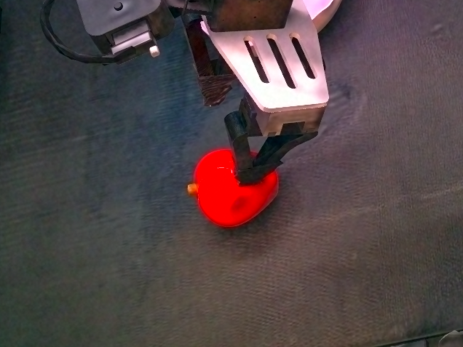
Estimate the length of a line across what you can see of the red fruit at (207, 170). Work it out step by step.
Physical span ~ 3.9 cm
Edges: (188, 193), (226, 149)
Apparent span = sqrt((226 - 188)**2 + (193 - 149)**2) = 58 px
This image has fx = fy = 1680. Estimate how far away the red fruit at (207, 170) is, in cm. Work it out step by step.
Distance from the camera = focal length * physical span / apparent span = 1680 * 3.9 / 58 = 113.0 cm
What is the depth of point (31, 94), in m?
1.274
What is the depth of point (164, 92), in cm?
122.5
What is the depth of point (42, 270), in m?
1.186
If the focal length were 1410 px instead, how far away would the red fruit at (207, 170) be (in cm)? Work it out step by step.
Distance from the camera = focal length * physical span / apparent span = 1410 * 3.9 / 58 = 94.8 cm
